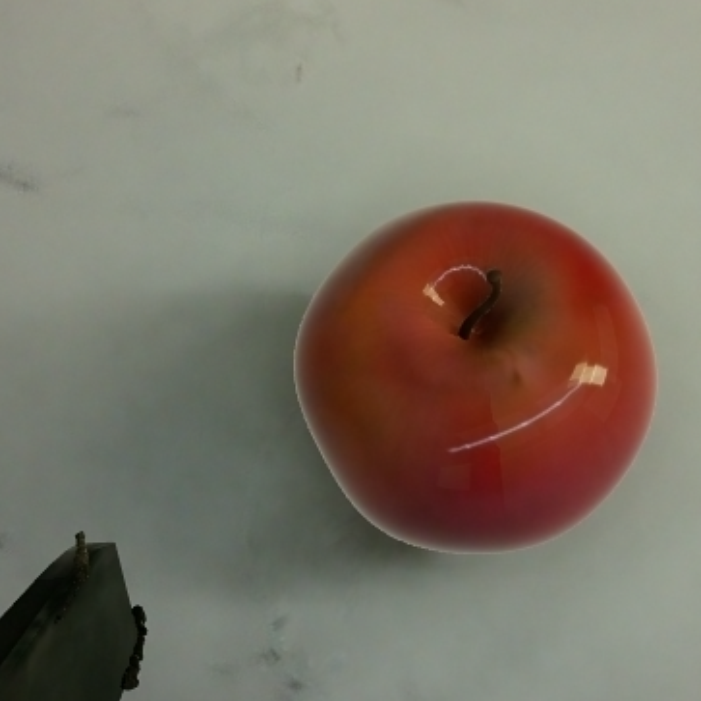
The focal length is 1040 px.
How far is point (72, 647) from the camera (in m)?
0.136
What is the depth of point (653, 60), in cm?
32.1
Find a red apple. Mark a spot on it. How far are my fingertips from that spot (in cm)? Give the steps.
Where the fingertips would meet: pixel (474, 586), depth ~ 15.3 cm
Red apple: pixel (464, 333), depth ~ 21.0 cm
Forward = object depth - fingertip depth = 21.0 - 15.3 = 5.7 cm
Right of the fingertips ~ -0.3 cm
Down from the fingertips ~ -4.0 cm
Total distance = sqrt(forward**2 + right**2 + down**2) = sqrt(5.7**2 + (-0.3)**2 + (-4.0)**2) = 7.0 cm
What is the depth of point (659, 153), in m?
0.308
